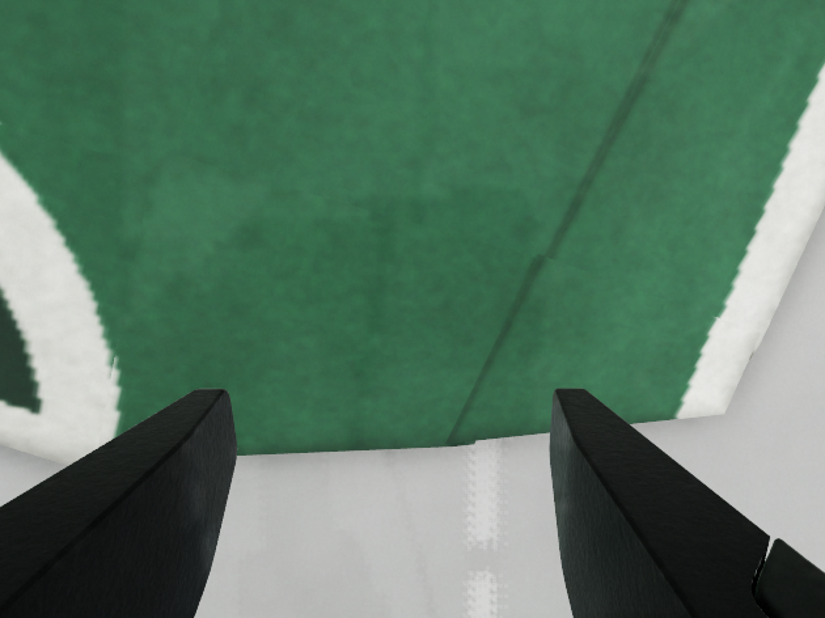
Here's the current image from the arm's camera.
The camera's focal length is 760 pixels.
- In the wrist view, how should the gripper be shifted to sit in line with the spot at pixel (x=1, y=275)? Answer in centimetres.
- left 7.0 centimeters; up 0.2 centimeters
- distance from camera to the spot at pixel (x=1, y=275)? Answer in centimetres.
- 13.1 centimeters
